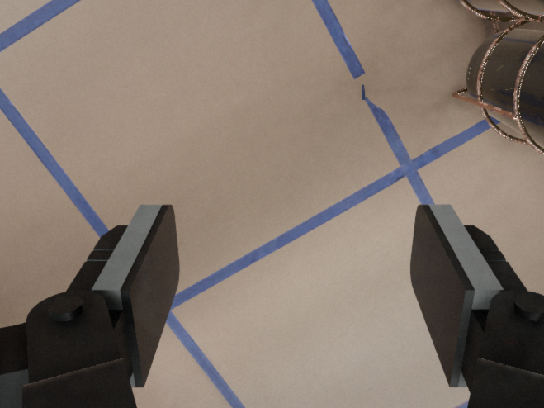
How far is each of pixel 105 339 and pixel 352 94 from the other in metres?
0.373

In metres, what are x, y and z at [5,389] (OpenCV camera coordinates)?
(-0.040, 0.028, 0.085)

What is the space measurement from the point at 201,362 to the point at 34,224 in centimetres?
18.5

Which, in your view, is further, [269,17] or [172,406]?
[172,406]

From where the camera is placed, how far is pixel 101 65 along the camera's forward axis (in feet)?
1.365

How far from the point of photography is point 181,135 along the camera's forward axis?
17.11 inches

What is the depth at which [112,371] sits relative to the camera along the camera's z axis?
0.230 feet

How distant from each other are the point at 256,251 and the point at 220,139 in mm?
99

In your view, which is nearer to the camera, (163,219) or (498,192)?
(163,219)

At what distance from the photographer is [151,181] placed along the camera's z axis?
0.445 metres

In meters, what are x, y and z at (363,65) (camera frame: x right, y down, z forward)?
(0.070, -0.106, 0.424)

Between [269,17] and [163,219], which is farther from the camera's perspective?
[269,17]

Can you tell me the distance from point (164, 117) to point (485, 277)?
36.2 cm

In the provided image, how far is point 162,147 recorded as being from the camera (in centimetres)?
43.7

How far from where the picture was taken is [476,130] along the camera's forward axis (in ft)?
1.455

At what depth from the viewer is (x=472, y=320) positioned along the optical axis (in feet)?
0.314

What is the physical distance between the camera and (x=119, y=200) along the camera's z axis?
1.473 ft

